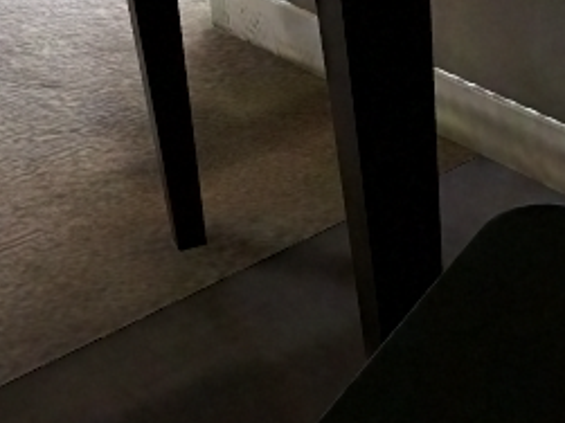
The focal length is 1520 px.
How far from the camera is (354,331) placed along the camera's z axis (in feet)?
5.185

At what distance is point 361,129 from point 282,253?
0.803 metres

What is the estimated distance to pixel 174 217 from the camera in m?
1.723

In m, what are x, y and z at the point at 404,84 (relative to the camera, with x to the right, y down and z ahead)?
(0.074, -0.078, 0.925)

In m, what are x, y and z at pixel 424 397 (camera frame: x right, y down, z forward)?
(0.068, 0.089, 0.727)

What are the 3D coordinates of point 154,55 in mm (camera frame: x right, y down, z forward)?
(-135, -165, 1614)

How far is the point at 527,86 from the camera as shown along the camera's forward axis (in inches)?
69.62

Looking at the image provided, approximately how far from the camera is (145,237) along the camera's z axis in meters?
1.781

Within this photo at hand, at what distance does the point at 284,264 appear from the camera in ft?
5.594

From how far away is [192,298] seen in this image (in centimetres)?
166.4

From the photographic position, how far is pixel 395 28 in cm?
90.5

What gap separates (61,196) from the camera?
1.882 metres

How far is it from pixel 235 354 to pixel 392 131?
0.668 m

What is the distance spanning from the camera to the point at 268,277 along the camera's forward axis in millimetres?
1684
